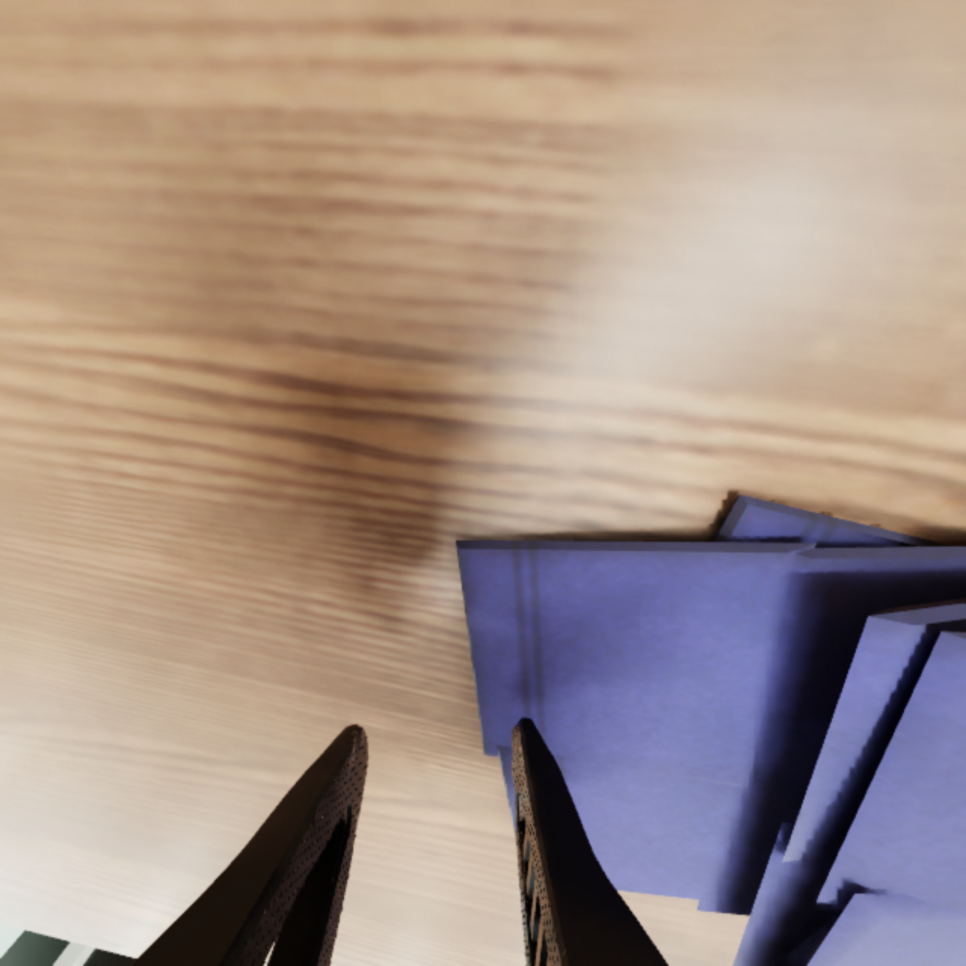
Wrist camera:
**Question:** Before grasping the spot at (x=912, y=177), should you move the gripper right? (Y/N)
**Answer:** Y

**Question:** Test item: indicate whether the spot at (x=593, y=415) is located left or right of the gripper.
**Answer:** right

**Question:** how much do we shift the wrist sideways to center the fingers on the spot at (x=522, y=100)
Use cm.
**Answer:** right 1.7 cm

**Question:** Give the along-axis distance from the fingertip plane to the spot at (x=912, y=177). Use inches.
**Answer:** 0.3 in

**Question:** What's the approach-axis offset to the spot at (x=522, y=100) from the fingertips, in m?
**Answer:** 0.014 m

